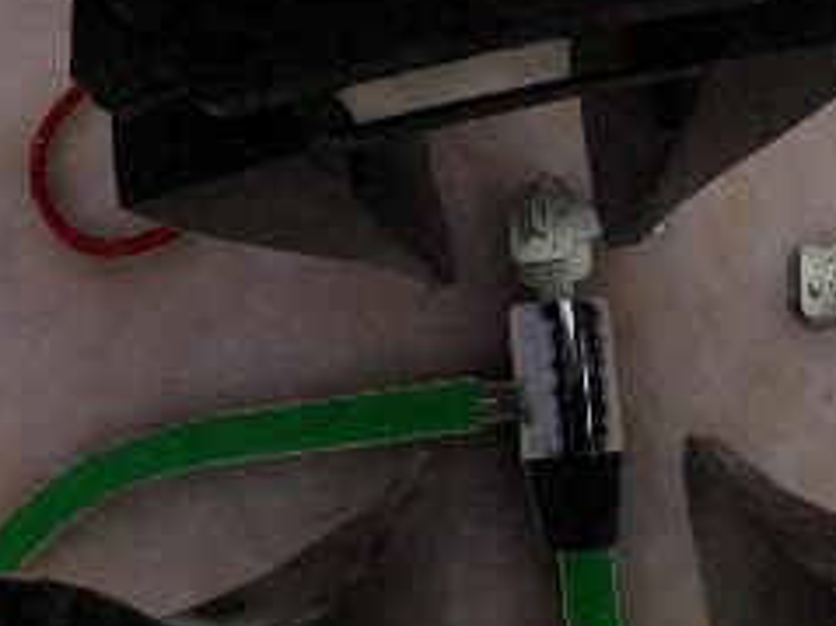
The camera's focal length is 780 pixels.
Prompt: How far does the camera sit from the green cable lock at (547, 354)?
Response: 16.4 centimetres.

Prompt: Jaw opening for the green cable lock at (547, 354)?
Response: 2.1 centimetres.

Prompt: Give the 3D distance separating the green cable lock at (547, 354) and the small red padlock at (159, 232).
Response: 11.0 centimetres.

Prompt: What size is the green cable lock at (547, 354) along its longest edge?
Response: 5.5 centimetres.

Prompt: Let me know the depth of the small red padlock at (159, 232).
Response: 19.0 centimetres.

